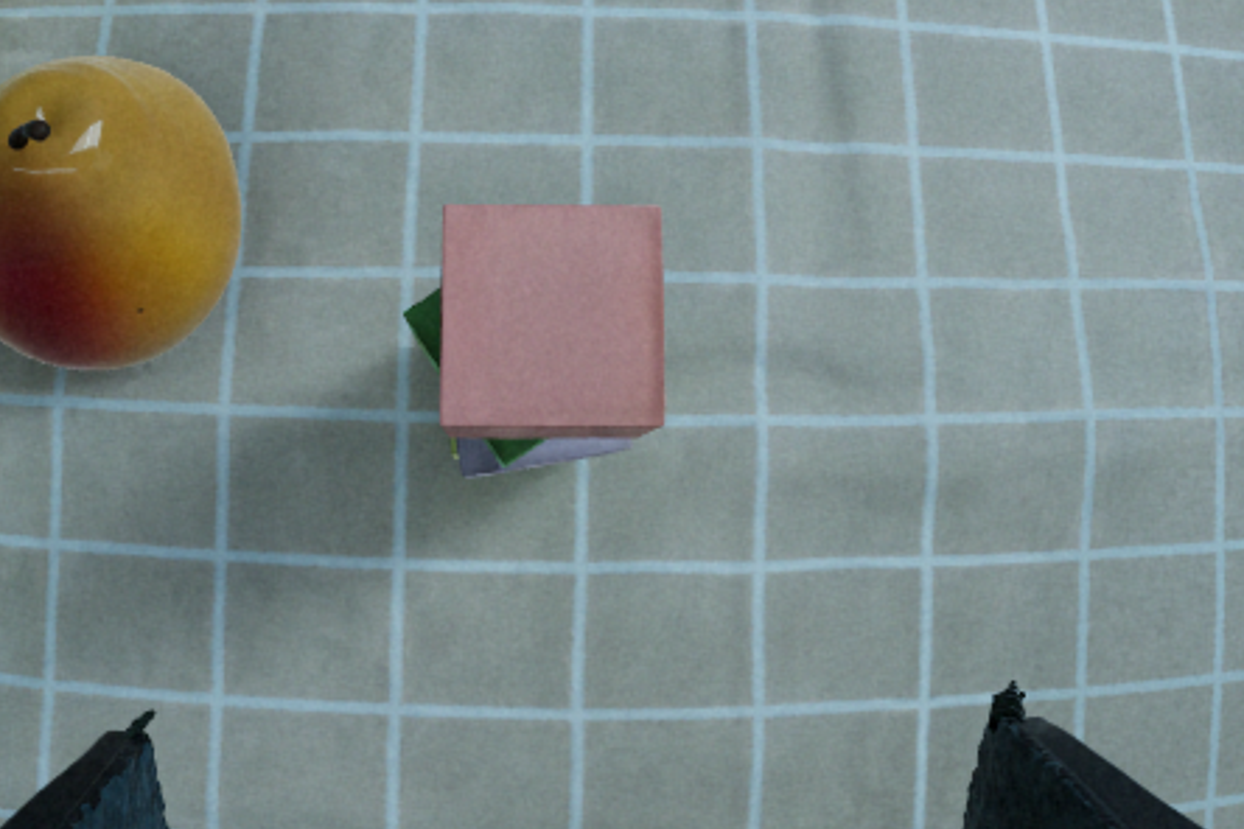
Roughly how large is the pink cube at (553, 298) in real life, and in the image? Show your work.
Real size ≈ 3.8 cm
Edge pixels: (553, 205), (553, 439)
Size in the image = 439 - 205 = 234 px
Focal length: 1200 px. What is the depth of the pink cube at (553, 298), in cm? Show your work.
Distance = focal length × real size / size in the image = 1200 × 3.8 / 234 = 19.5 cm
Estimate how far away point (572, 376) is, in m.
0.18
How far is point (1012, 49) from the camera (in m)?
0.34
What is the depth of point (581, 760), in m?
0.29
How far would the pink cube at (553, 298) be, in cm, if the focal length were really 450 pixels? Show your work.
Distance = focal length × real size / size in the image = 450 × 3.8 / 234 = 7.3 cm
